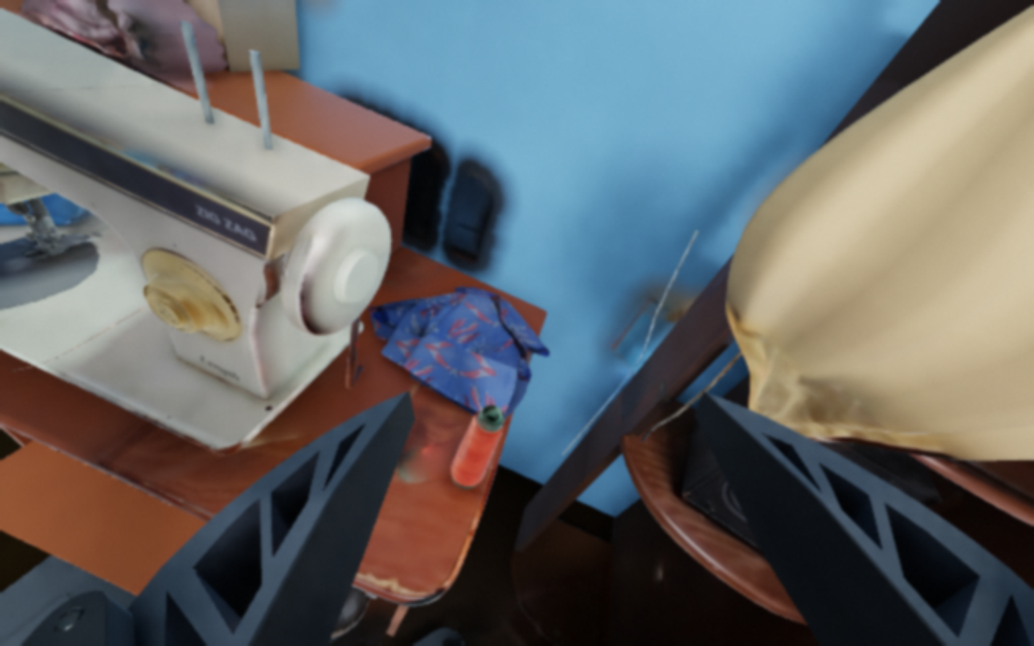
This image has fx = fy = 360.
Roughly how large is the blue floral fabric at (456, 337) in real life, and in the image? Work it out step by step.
Physical size ~ 23.0 cm
Edge pixels: (397, 302), (529, 381)
Size in pixels = sqrt((529 - 397)**2 + (381 - 302)**2) = 154 px
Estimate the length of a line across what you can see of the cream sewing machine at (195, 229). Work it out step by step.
Physical size ~ 27.9 cm
Edge pixels: (195, 44), (195, 444)
Size in pixels = 444 - 44 = 400 px
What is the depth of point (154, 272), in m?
0.250
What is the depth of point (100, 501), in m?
0.688
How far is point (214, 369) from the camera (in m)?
0.318
